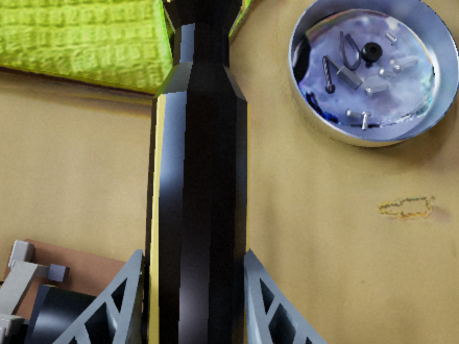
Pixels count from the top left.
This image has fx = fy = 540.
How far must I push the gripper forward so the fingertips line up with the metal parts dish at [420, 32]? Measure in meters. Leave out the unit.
0.197
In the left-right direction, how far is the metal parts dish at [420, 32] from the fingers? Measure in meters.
right by 0.125
